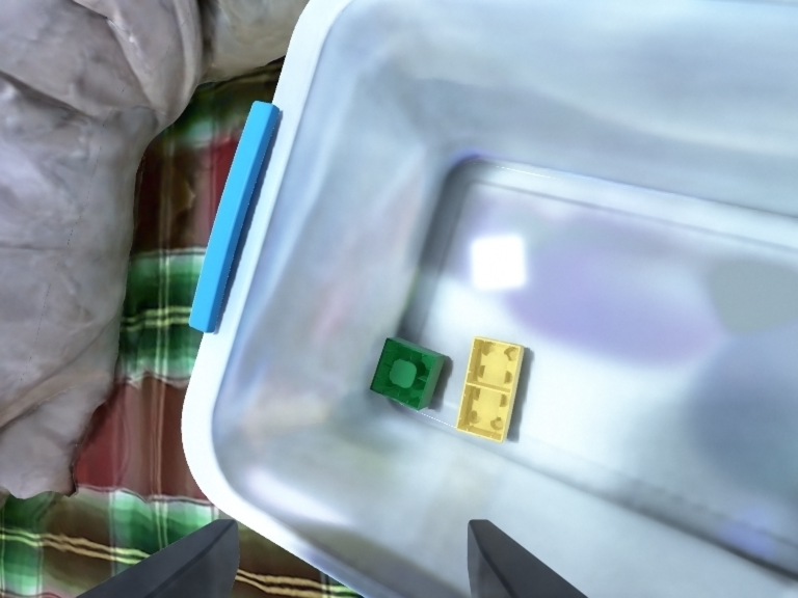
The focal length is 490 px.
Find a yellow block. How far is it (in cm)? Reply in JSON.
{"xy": [495, 374], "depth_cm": 23.5}
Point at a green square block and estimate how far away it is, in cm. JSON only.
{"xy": [403, 377], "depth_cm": 24.0}
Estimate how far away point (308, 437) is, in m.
0.192
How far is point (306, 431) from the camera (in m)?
0.194
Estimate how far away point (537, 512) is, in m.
0.192
